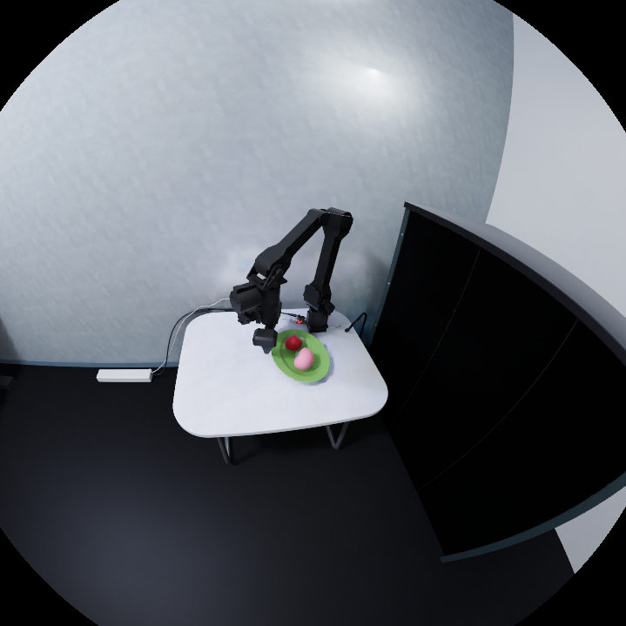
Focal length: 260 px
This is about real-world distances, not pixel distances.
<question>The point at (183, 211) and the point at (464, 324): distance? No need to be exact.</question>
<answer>About 89 centimeters.</answer>
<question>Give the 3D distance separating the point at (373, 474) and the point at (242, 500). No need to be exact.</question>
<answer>About 46 centimeters.</answer>
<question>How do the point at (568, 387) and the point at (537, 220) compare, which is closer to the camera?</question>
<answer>The point at (568, 387).</answer>
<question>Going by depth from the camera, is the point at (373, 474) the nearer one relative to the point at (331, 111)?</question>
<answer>No.</answer>
